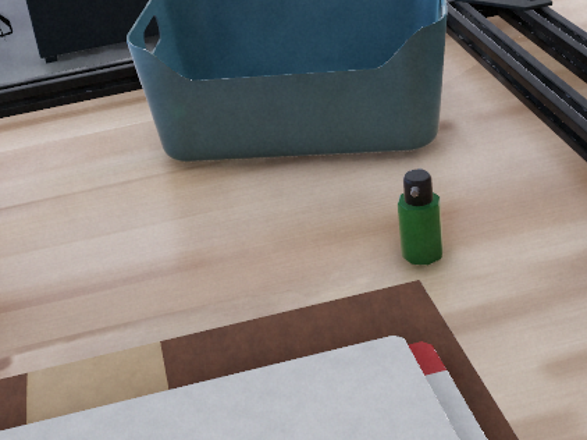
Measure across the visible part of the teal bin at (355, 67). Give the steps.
True size: about 18.1 cm
Edges: (137, 75), (444, 49)
Apparent size = sqrt((444 - 137)^2 + (75 - 49)^2) = 308 px
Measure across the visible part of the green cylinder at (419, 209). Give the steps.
True size: about 4.9 cm
Edges: (417, 169), (422, 264)
Apparent size = sqrt((422 - 417)^2 + (264 - 169)^2) = 95 px
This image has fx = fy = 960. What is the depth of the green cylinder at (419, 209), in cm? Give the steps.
Distance from the camera = focal length * true size / apparent size = 960 * 4.9 / 95 = 49.5 cm
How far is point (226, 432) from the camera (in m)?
0.217
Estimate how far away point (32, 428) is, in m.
0.227
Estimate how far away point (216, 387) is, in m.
0.230
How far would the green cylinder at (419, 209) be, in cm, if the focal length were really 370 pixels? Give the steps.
Distance from the camera = focal length * true size / apparent size = 370 * 4.9 / 95 = 19.1 cm
